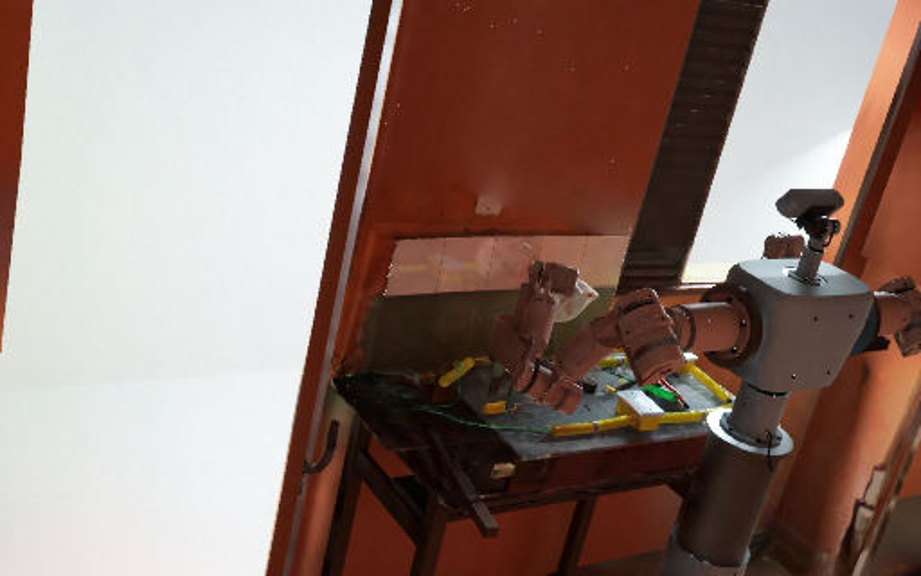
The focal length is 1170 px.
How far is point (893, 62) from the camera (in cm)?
367.6
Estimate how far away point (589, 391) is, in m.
2.94
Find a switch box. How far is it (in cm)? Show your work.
Location: (652, 418)
Edge pixels: (619, 390), (656, 427)
Apparent span = √((656 − 619)² + (427 − 390)²) = 52 px
True span ≈ 12.5 cm
Distance = focal length × true span / apparent span = 1170 × 12.5 / 52 = 281.2 cm
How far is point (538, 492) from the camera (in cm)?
264.0
